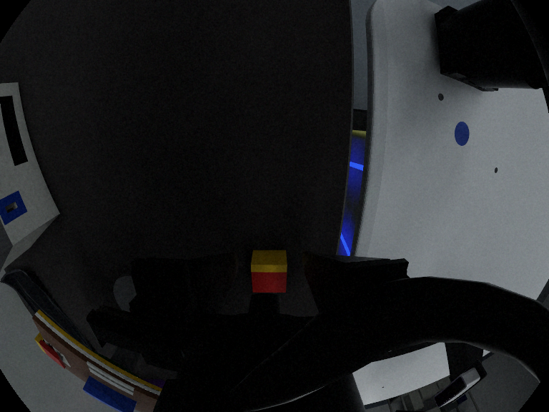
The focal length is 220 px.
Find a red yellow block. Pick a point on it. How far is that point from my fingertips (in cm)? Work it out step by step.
Where the fingertips would meet: pixel (271, 254), depth ≈ 16.0 cm
Red yellow block: pixel (269, 281), depth ≈ 15.8 cm
Forward = object depth − fingertip depth = 15.8 − 16.0 = -0.2 cm
Right of the fingertips ≈ -0.2 cm
Down from the fingertips ≈ 2.1 cm
Total distance = √(forward² + right² + down²) = √((-0.2)² + (-0.2)² + 2.1²) = 2.1 cm
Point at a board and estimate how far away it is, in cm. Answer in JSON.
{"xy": [103, 381], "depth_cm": 9.0}
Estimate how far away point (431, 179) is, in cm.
13.6
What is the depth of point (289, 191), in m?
0.15
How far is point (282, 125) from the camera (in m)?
0.14
